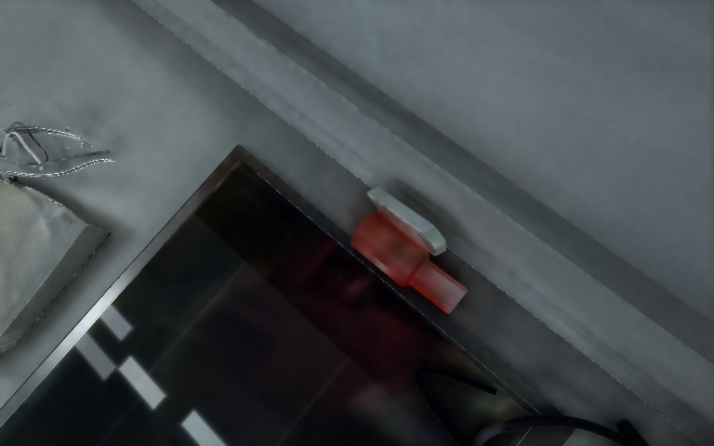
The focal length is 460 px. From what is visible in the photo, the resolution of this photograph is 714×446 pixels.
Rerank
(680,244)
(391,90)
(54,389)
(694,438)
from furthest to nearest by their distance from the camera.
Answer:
(54,389) → (694,438) → (391,90) → (680,244)

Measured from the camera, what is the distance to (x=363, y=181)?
0.347m

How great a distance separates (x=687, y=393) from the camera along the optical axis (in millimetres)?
251

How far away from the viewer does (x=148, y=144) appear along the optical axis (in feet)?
1.273

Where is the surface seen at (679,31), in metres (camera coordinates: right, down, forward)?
(0.069, -0.041, 0.099)

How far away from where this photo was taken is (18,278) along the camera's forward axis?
350 mm

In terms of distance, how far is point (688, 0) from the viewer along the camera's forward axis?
0.092m

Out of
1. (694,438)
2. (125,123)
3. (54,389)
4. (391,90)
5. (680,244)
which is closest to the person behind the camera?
(680,244)

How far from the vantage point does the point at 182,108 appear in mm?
391

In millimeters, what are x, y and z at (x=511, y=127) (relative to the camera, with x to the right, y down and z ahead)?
(62, -38, 184)

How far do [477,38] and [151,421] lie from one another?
0.323 m

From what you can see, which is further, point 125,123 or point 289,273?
point 125,123

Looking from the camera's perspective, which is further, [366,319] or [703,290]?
[366,319]

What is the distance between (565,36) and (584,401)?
0.813ft

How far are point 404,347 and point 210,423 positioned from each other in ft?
0.473

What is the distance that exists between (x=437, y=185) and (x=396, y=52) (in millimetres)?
85

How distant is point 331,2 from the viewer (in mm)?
206

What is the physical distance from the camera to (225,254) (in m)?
0.347

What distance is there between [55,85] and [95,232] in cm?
16.2

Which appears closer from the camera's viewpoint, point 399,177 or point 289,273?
point 399,177

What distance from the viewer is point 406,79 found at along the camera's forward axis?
0.712ft

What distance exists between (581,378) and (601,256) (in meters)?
0.119

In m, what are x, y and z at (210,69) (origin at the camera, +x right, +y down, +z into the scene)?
(-0.126, -0.132, 0.396)
